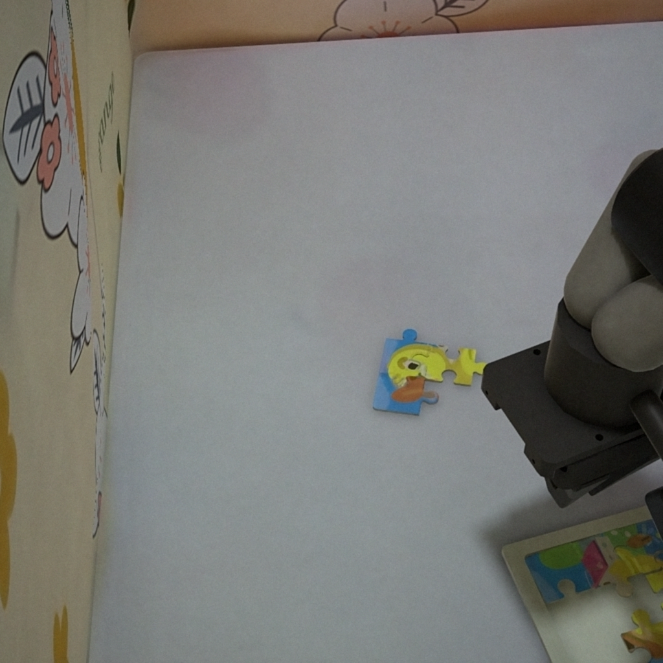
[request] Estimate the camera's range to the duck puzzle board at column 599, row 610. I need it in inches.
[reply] 26.9 in
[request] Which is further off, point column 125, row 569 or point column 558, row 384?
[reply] point column 125, row 569
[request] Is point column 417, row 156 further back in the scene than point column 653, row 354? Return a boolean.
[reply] true
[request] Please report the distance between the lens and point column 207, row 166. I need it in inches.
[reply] 36.7 in
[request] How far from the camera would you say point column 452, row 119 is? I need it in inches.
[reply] 37.8 in
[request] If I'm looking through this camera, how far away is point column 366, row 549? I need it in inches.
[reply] 28.2 in
